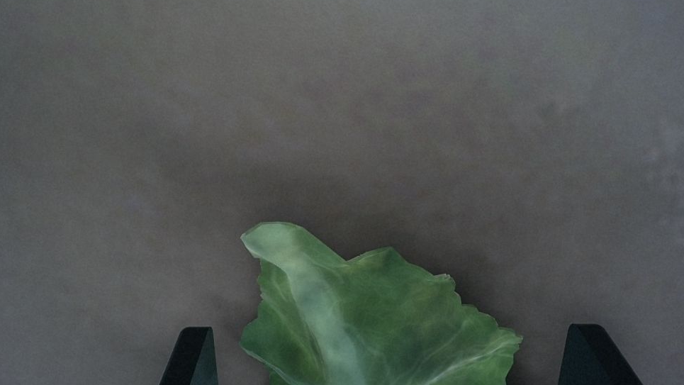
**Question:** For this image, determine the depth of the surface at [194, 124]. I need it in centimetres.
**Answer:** Roughly 12.7cm

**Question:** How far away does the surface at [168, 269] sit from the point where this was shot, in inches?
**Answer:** Roughly 5.6in

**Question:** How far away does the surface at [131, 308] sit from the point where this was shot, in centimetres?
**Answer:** Roughly 14.6cm

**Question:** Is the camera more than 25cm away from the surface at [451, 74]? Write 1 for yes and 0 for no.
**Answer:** 0

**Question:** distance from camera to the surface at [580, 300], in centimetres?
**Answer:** Roughly 14.6cm

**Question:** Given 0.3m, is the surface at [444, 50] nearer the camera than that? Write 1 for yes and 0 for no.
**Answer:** 1

